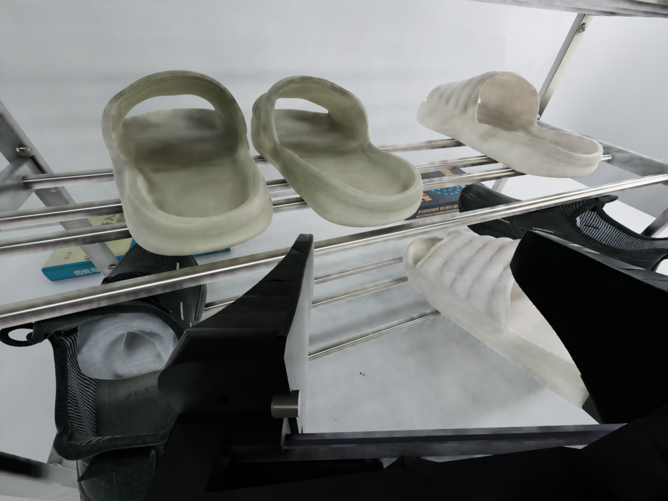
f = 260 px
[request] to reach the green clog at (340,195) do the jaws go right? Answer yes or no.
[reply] No.
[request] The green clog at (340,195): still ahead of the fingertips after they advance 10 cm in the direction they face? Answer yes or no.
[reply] No.
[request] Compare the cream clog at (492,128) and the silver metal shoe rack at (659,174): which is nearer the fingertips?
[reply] cream clog
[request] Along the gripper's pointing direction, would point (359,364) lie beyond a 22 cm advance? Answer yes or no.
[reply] No.
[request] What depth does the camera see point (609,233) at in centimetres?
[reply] 34.6
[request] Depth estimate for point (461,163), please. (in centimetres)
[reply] 30.1
